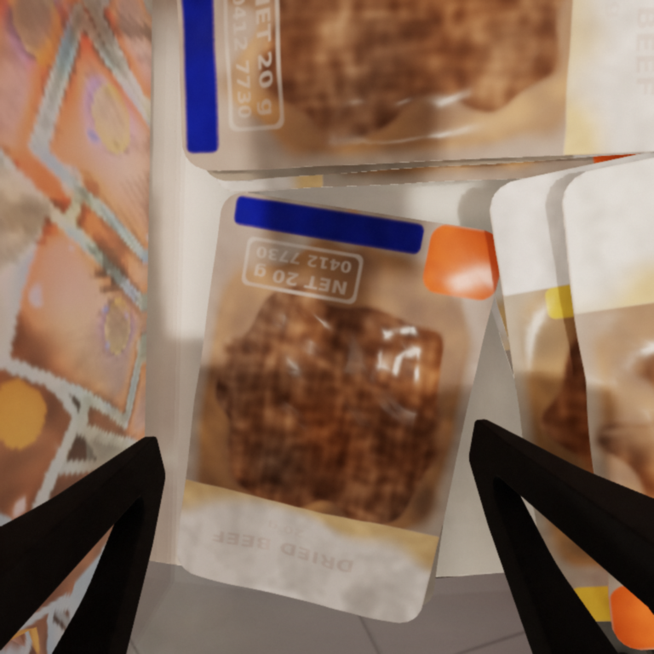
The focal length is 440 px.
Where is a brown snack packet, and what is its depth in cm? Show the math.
Pixel: (289, 381)
Opposite edges: (304, 600), (365, 211)
Span in pixels = sqrt((365 - 304)^2 + (600 - 211)^2) = 394 px
Real span: about 12.2 cm
Distance from the camera = focal length * real span / span in pixels = 440 * 12.2 / 394 = 13.6 cm
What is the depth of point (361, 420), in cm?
12.6
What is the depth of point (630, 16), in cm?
9.5
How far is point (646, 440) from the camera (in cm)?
10.3
